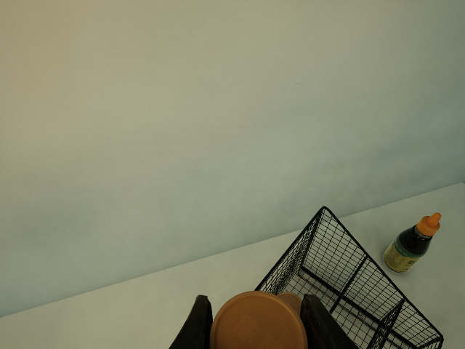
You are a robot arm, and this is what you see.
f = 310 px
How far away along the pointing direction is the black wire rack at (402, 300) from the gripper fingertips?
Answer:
Estimated 26.4 cm.
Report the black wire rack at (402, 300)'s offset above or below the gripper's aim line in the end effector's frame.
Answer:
Move the gripper 23.2 cm down.
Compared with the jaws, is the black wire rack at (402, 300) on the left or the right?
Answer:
The black wire rack at (402, 300)? right.
